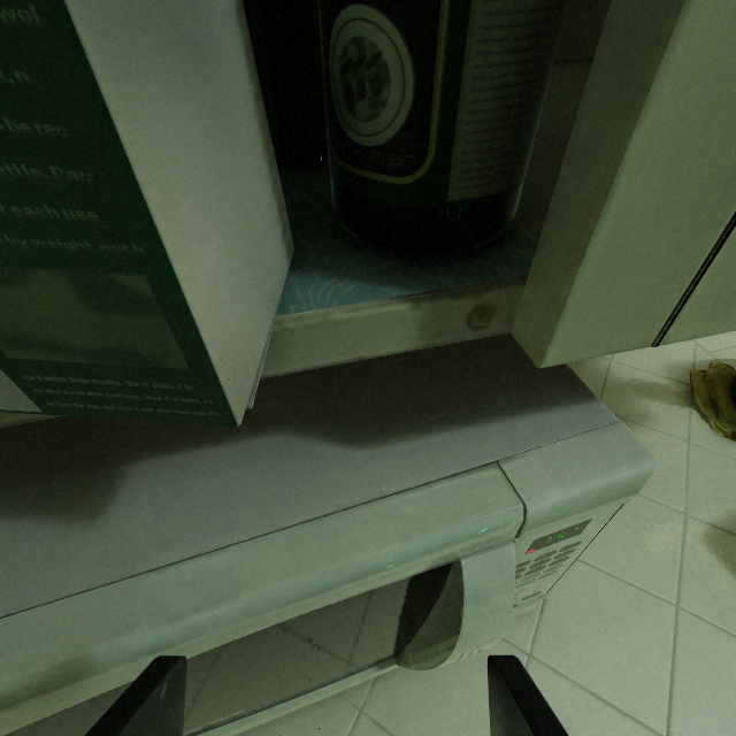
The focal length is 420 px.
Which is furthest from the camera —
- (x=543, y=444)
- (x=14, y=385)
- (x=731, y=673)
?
(x=731, y=673)

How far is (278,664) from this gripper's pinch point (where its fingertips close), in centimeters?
16.8

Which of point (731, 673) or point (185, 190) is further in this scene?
point (731, 673)

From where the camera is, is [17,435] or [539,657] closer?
[17,435]

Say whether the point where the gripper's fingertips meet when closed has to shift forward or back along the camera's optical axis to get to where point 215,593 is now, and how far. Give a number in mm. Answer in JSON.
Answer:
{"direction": "forward", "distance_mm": 64}

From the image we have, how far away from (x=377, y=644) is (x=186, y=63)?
323 mm

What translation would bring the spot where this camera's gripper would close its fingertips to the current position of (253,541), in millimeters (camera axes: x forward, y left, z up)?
(79, 43, 2)

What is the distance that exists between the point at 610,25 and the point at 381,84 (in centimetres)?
5.5

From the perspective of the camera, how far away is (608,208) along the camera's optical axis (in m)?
0.10

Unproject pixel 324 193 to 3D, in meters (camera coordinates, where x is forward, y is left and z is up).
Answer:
(0.194, 0.020, 0.081)

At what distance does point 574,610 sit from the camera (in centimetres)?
39.8

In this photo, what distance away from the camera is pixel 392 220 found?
0.14 m

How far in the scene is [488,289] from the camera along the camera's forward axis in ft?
0.47

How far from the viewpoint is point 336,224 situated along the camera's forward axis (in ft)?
0.56

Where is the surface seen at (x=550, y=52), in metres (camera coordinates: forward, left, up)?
(0.119, -0.052, 0.090)

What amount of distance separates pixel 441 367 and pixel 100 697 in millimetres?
229

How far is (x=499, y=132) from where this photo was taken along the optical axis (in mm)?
123

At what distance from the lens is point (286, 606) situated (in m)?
0.17

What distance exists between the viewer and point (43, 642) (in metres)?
0.16

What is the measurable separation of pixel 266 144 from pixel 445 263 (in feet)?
0.23

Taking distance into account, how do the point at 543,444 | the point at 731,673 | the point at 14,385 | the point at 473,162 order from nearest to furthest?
the point at 14,385
the point at 473,162
the point at 543,444
the point at 731,673

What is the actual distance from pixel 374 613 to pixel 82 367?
0.21 m

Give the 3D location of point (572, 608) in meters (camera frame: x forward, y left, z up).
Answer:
(0.399, -0.194, -0.229)

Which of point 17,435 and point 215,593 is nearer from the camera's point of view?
point 215,593

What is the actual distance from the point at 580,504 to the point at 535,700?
0.482ft

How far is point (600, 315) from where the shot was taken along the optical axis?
0.13 metres

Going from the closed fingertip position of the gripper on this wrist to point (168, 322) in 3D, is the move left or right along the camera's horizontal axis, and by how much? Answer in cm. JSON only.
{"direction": "left", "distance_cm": 2.8}
